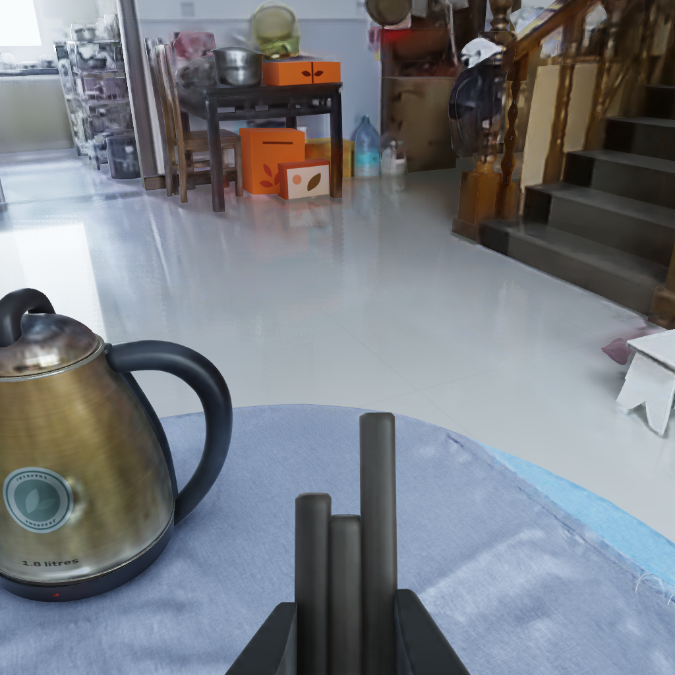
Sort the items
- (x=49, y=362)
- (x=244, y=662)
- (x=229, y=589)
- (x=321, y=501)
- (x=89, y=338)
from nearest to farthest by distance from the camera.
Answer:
(x=244, y=662) → (x=321, y=501) → (x=49, y=362) → (x=89, y=338) → (x=229, y=589)

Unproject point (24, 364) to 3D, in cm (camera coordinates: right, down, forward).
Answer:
(-22.5, 1.9, 44.3)

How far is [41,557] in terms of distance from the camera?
0.479 meters

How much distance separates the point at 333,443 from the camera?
693 millimetres

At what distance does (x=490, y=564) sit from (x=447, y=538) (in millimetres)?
45

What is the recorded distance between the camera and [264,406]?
2.514 ft

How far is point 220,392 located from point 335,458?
19.7cm

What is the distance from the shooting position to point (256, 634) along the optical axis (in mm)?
91

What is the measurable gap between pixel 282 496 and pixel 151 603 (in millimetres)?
160

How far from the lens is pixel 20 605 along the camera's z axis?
499 mm

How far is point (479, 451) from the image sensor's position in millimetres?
675

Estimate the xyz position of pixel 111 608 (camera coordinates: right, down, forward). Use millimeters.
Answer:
(-182, 217, 495)

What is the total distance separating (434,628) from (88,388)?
1.399 feet

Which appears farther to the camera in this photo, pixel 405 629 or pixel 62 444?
pixel 62 444

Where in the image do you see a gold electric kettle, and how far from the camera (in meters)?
(95, 523), 0.477 meters

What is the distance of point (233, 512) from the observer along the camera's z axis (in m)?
0.594

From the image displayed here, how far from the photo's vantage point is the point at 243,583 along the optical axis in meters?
0.516

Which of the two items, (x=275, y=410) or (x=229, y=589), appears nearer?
(x=229, y=589)
